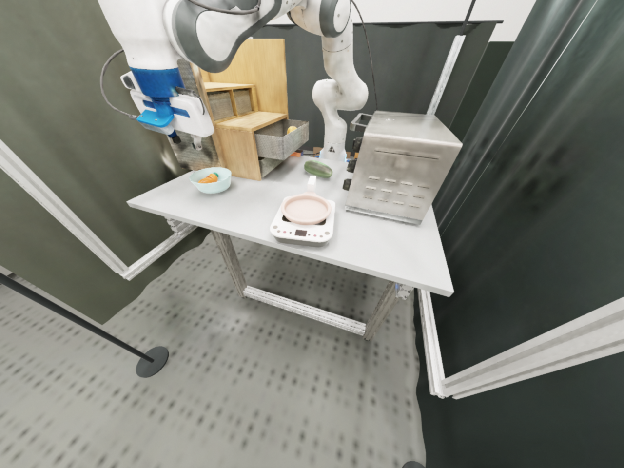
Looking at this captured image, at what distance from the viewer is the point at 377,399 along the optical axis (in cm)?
89.3

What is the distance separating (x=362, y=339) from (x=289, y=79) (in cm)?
195.2

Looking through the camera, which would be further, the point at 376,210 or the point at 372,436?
the point at 372,436

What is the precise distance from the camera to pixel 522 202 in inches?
22.09

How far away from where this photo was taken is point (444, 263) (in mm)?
422

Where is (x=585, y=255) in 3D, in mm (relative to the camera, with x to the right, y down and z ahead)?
(571, 45, 386)

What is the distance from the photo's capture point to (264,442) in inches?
30.66

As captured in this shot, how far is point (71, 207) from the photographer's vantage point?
580mm

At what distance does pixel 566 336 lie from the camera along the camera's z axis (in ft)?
0.697

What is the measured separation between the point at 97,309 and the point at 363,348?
121.7 cm

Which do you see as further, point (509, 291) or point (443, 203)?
point (443, 203)

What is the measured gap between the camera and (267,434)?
0.797 metres

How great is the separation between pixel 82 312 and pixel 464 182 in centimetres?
172.8

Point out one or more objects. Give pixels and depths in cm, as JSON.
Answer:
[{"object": "light blue bowl", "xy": [224, 173], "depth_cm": 66.6}, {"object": "white stove", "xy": [322, 236], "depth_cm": 42.6}, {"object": "silver toaster oven", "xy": [419, 167], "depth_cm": 42.6}, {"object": "pink pan", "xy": [294, 207], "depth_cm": 50.8}]

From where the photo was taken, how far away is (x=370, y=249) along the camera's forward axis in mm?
448

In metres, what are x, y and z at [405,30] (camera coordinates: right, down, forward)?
(0.575, -1.247, 1.132)

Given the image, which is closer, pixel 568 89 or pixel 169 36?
pixel 169 36

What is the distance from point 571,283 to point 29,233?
1.340 meters
